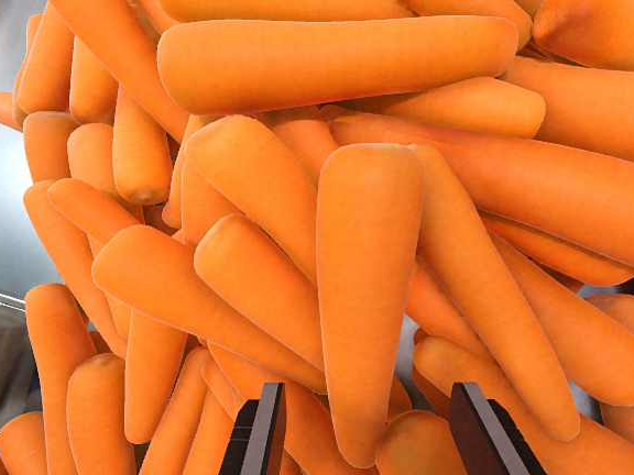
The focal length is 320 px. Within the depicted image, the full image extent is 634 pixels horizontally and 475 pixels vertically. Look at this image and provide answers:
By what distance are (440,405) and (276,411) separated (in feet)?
0.482

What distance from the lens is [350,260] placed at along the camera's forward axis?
0.138m

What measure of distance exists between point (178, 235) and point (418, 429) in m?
0.229

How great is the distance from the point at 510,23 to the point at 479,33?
0.018 metres

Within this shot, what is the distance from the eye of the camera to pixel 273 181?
15.5 cm

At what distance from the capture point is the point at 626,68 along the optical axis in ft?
0.525

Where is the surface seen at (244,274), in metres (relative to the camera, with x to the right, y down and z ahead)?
(-0.036, 0.018, 0.164)

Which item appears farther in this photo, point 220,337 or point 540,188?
point 220,337

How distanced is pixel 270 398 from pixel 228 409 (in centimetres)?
16.2

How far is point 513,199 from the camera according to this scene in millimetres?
149

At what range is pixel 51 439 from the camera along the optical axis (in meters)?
0.283

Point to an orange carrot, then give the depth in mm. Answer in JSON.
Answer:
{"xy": [538, 178], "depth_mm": 142}

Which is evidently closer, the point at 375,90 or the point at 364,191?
the point at 364,191

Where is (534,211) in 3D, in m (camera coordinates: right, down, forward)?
(0.102, -0.012, 0.147)

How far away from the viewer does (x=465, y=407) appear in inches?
4.08

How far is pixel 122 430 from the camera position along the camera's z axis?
0.280 m

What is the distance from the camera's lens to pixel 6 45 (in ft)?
1.752

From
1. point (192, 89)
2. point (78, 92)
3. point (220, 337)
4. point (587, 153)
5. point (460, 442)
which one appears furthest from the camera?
point (78, 92)
